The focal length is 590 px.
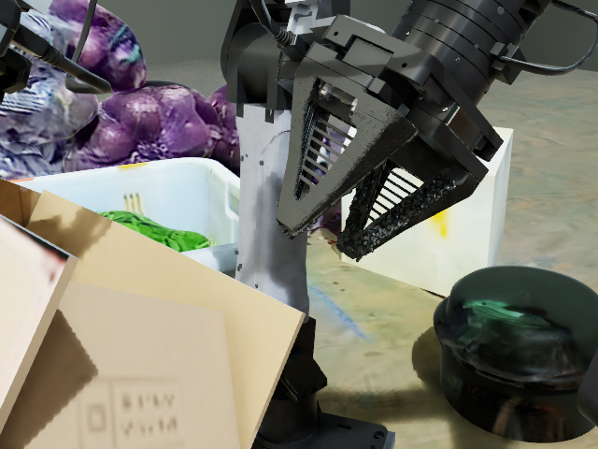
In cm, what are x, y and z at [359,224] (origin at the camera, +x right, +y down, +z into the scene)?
(3.5, 0.0, 34.1)

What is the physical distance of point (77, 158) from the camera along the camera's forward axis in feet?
3.948

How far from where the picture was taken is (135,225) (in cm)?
95.3

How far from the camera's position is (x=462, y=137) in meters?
0.293

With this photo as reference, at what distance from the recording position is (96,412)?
0.190m

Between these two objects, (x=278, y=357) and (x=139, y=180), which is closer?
(x=278, y=357)

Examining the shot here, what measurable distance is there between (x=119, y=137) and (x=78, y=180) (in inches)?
9.06

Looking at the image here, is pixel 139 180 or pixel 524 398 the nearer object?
pixel 524 398

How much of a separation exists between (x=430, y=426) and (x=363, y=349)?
0.785 feet

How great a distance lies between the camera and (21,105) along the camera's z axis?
106.4 cm

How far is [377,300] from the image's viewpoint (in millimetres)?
1335

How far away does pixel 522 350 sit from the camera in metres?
0.859

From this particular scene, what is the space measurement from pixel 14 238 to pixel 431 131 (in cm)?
18.7

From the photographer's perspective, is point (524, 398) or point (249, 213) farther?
point (524, 398)

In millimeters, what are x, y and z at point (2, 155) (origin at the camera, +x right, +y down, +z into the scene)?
(-550, -127, 1088)

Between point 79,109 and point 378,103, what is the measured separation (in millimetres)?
1025

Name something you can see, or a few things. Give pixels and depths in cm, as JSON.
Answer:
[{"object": "dark green cylinder", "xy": [502, 334], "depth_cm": 87.2}]

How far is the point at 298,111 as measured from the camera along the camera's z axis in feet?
0.949
